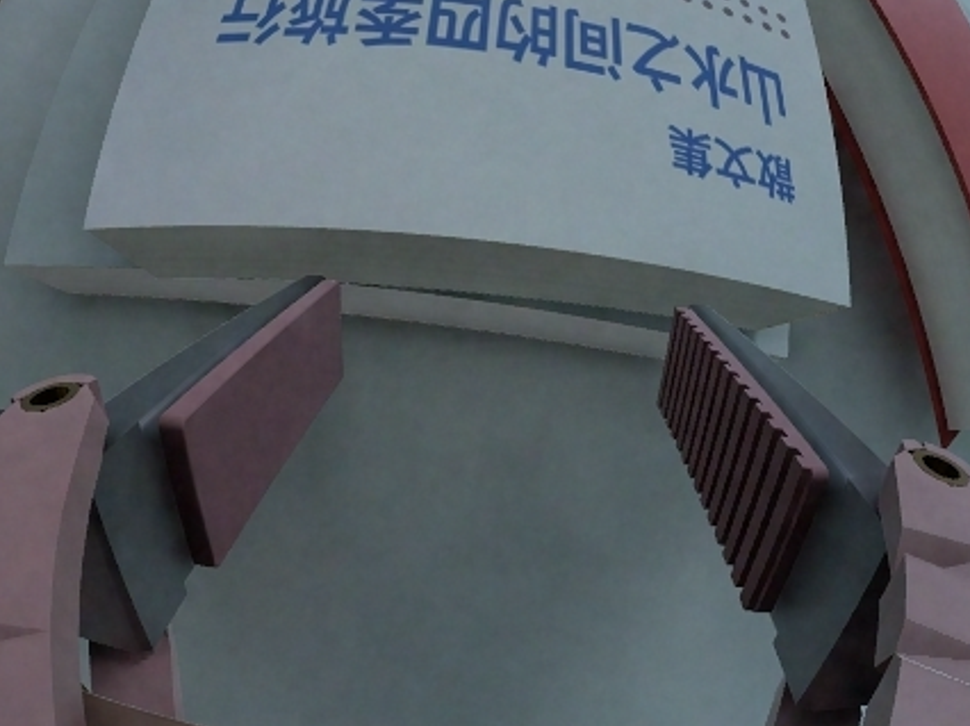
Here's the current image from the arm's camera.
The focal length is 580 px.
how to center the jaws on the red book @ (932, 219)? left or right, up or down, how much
right 0.151 m; up 0.029 m

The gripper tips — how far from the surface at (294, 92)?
about 0.064 m

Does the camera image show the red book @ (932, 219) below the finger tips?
no

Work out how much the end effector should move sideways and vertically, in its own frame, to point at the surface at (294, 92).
left 0.041 m; up 0.048 m

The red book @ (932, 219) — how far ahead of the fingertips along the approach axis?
about 0.077 m

